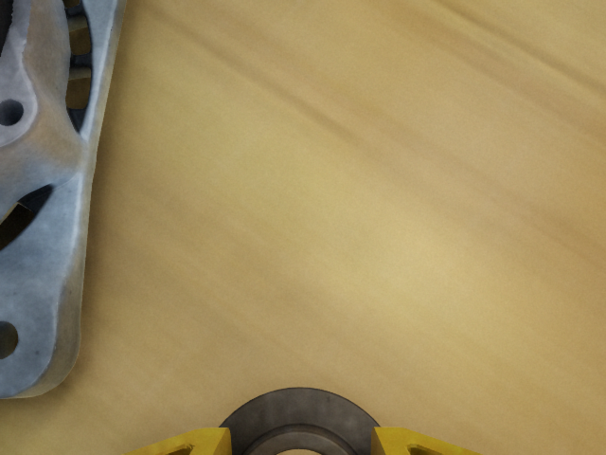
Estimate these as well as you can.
How far is the spot at pixel (543, 77) from where the picture was taken, in cm? Leave out the unit.

16.2

Tell me the distance between the camera and the spot at pixel (372, 333). In cm, please. Leave out the unit.

14.2

Depth of the spot at pixel (170, 373) from the viewer, in cm? Leave out the unit.

13.9

The spot at pixel (74, 173) and the spot at pixel (151, 59): which of them is farther from the lens?

spot at pixel (151, 59)

Tell me how far it is between the spot at pixel (170, 373) and the spot at pixel (74, 173). In cm, please. Leave out the unit.

5.7

Please report the distance between the lens and the spot at pixel (244, 333). In cm, please. Leave out the unit.

14.2

Say the depth of the spot at pixel (181, 110). In cm, please. Leave out the unit.

16.0

